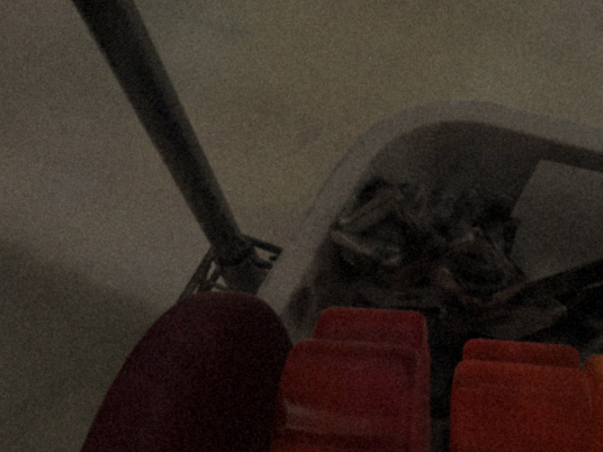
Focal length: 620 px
ok so the point at (399, 168) and the pale triangular sheet seen at (569, 227), which one is further away from the camera in this shot The point at (399, 168).
Calculate the distance from the point at (177, 314) to the point at (159, 399). [cm] A rough figure will do. Spell it out. Three centimetres.
Find the depth of the point at (177, 314). [cm] A rough figure will do. Spell it out. Sixteen centimetres.
how far the pale triangular sheet seen at (569, 227) from the point at (385, 340)
[cm] A rough figure will do. Spell it out. Thirteen centimetres.
Which of the point at (385, 340) and the point at (309, 304) is at the front, depth-wise? The point at (385, 340).
From this vantage point, how far off is the point at (385, 219)? [cm] A rough figure will do. Spell it out. Twenty-seven centimetres.
